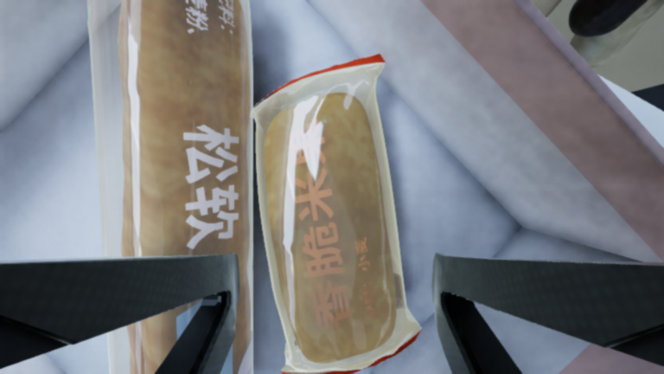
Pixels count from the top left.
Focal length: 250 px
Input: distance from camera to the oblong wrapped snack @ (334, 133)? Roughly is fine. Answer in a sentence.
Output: It's 8 cm away.
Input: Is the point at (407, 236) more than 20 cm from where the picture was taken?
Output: No
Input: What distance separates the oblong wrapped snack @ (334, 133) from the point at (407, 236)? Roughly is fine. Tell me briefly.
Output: About 6 cm.
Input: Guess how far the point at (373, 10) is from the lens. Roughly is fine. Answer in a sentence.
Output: I'd estimate 7 cm.
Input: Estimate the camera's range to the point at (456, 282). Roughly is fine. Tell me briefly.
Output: Approximately 6 cm.
